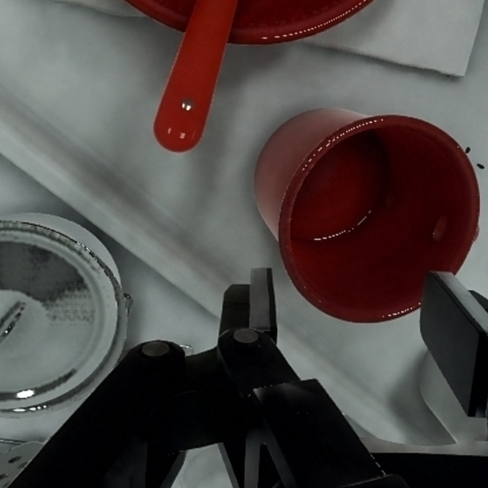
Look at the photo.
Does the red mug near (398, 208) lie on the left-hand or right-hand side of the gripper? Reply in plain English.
Aligning the TCP with the red mug near (398, 208) requires a shift to the right.

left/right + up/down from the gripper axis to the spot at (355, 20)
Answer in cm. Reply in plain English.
The in-plane displacement from the gripper axis to the spot at (355, 20) amounts to 2.6 cm right and 8.5 cm up.

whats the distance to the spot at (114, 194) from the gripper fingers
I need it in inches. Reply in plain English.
Distance from the claw tips to the spot at (114, 194) is estimated at 5.8 in.

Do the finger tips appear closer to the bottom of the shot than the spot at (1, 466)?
No.

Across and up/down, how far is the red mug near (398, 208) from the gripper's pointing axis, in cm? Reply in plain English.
Aligning the claw with the red mug near (398, 208) in the end effector's frame takes 5.2 cm right and 1.3 cm down.

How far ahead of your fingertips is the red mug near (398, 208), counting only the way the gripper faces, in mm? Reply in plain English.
Along where the gripper points, the separation between its tips and the red mug near (398, 208) is 133 mm.

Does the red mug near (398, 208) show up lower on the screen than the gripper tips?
No.

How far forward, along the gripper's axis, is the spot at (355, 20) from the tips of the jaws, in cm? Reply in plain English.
Measured along the approach axis, the fingertips are short of the spot at (355, 20) by 14.3 cm.

